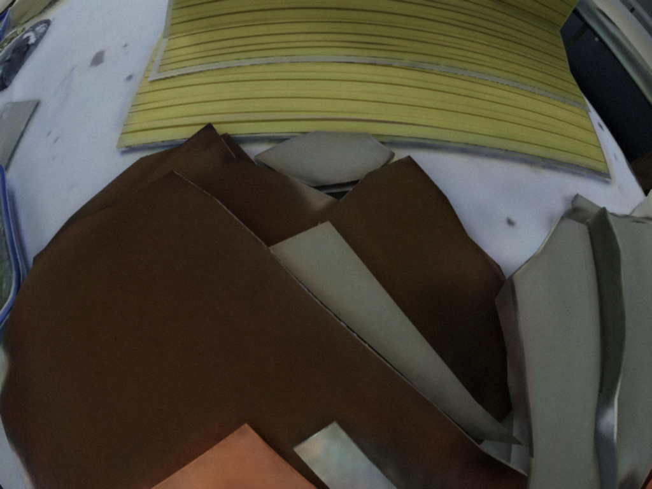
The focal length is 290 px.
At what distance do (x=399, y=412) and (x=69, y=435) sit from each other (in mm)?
242

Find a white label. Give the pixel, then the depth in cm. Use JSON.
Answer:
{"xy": [348, 461], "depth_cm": 12.2}

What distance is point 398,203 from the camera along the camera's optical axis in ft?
0.74

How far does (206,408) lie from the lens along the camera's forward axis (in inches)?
5.60

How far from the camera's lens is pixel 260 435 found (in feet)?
0.44

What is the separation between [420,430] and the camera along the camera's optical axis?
0.13 meters

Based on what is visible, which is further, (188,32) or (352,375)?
(188,32)

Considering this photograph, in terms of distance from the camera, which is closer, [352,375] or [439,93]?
[352,375]

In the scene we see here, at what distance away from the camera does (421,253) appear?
8.71 inches

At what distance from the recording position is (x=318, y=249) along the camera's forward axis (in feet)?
0.62

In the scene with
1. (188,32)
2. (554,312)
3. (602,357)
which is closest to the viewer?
(554,312)

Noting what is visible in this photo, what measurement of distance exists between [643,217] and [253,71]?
2.103ft

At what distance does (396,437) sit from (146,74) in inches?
16.63

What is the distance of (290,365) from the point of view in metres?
0.15

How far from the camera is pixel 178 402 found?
0.471 ft

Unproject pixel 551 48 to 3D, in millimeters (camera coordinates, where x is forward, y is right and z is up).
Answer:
(322, 396, 344)

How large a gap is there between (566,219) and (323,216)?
0.22 m

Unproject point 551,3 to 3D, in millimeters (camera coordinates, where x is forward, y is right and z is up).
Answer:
(268, 387, 413)
